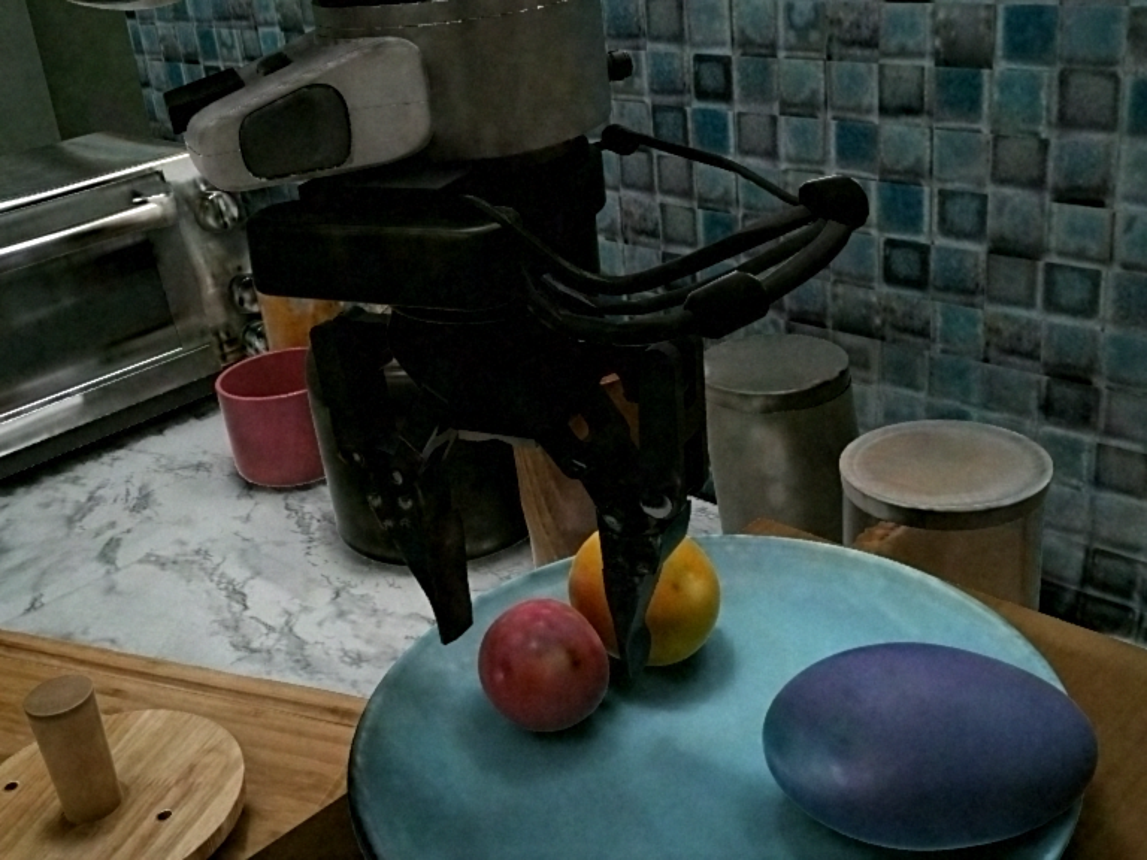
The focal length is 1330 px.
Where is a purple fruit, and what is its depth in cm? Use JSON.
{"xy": [931, 733], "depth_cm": 40.9}
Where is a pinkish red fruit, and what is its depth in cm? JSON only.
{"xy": [560, 681], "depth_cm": 48.6}
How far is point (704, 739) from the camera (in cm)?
49.7
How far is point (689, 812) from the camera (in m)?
0.462
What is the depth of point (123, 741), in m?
0.688
